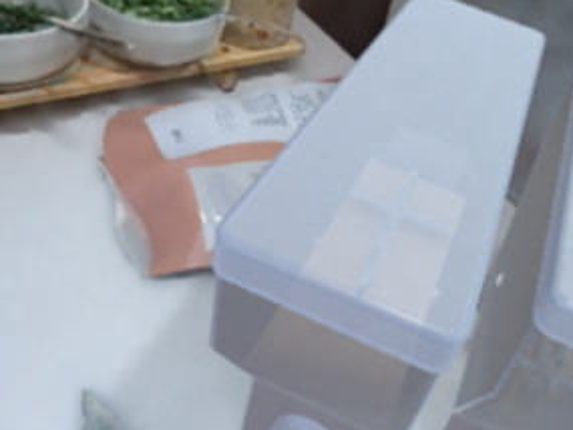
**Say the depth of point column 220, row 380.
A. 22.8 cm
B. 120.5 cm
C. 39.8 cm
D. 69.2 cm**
C

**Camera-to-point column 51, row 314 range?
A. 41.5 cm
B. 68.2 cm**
A

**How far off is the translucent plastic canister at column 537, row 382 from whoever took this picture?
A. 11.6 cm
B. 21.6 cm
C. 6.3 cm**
B

